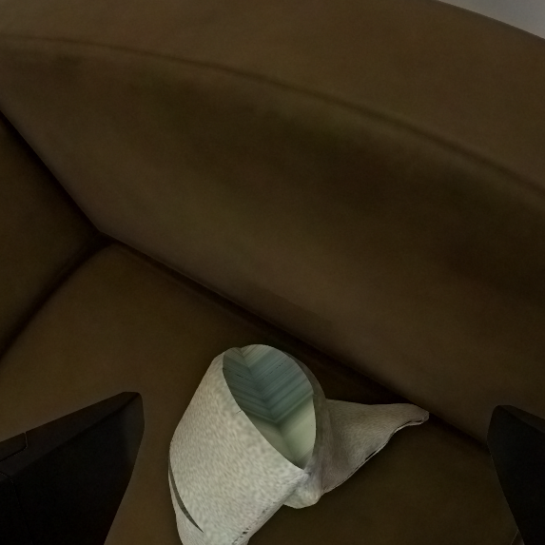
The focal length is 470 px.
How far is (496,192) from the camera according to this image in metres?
0.131

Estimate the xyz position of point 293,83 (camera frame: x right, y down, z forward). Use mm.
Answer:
(7, -69, 161)

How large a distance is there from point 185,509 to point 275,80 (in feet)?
0.738

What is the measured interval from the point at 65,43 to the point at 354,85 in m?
0.169

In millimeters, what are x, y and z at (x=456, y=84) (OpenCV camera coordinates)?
(63, -68, 148)

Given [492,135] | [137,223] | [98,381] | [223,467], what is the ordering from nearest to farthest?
[492,135]
[223,467]
[98,381]
[137,223]

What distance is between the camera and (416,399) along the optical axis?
33.3cm

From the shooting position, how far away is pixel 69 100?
10.55 inches

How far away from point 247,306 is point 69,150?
0.205 metres

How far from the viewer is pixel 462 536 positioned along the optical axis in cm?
26.8

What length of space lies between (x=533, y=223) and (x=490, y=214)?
14 millimetres

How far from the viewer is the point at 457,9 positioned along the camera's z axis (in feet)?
0.574

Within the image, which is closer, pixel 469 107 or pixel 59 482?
pixel 59 482

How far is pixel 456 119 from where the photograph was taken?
140mm

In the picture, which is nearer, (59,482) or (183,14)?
(59,482)

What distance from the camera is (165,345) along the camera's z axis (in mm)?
398

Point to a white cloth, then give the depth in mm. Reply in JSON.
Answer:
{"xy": [251, 462], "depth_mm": 216}

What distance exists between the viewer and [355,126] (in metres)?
0.151
